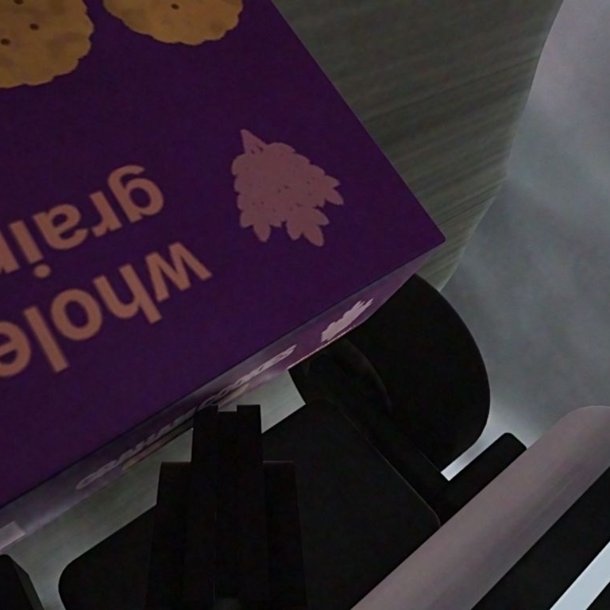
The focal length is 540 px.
**Along the approach direction, how far must the gripper still advance to reach the point at 538,457, in meters?**
approximately 0.099m

**To center the gripper on the point at 538,457, go left or right?**
right

**From the tips of the fingers, how far forward along the approach axis is the point at 185,192, in meters?**
approximately 0.027m

**How far would the fingers have to move in a straight line to touch the point at 213,52, in meters?**
approximately 0.091m

